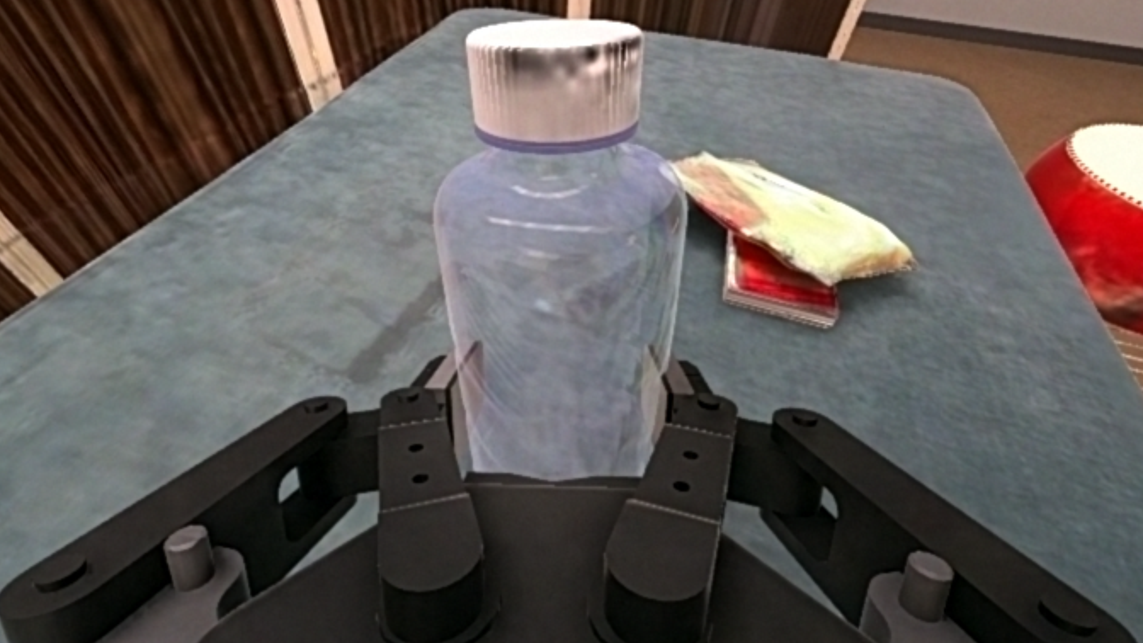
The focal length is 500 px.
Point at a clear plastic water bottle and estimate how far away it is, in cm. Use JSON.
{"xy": [580, 318], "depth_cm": 9.1}
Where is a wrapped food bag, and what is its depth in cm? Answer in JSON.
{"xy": [795, 216], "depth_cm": 35.0}
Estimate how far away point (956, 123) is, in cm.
55.9
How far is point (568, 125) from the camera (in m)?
0.084
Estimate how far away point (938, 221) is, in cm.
43.0
